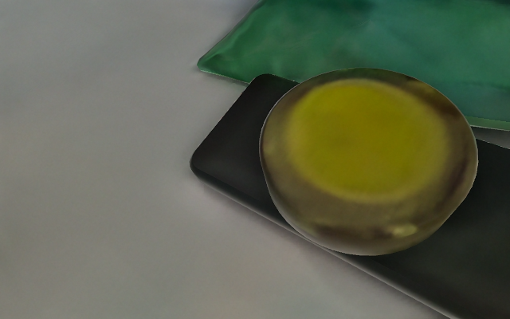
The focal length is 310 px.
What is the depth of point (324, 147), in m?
0.108
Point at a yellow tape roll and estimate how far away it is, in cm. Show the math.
Position in the image: (382, 179)
Opposite edges: (260, 161), (477, 161)
Span in pixels = 477 − 260 = 217 px
True span ≈ 6.7 cm
Depth = focal length × true span / span in pixels = 310 × 6.7 / 217 = 9.6 cm
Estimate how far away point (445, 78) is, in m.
0.135
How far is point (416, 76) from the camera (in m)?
0.140
